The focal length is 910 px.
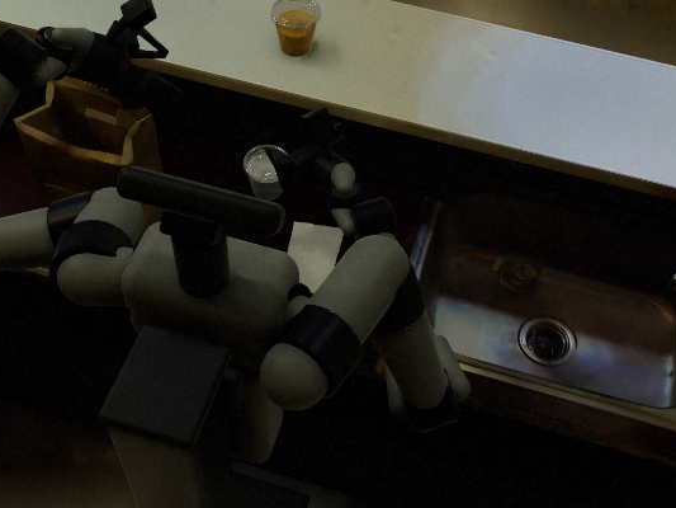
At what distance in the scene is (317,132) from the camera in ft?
4.683

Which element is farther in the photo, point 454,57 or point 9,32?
point 454,57

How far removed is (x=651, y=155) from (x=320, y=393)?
0.807 meters

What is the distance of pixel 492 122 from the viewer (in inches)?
60.90

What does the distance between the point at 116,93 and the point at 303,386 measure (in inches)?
22.23

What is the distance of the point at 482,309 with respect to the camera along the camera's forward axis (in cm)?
181.4

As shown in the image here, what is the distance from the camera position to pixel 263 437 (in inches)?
49.88

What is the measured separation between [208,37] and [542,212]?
0.710 meters

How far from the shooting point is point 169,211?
93.4cm

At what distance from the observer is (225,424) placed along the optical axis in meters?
1.130

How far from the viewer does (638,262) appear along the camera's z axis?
1784mm

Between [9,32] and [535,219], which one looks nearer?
[9,32]

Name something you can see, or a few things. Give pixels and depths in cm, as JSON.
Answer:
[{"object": "sink strainer plug", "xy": [516, 280], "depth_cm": 185.4}]

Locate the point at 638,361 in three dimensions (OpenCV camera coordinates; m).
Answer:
(0.581, 0.207, 1.761)

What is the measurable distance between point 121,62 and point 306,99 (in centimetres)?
37.5

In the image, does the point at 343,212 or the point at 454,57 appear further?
the point at 454,57

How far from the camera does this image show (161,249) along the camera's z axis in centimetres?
106.5

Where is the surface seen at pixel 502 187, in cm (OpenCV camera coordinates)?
(31.9, -12.9, 176.1)
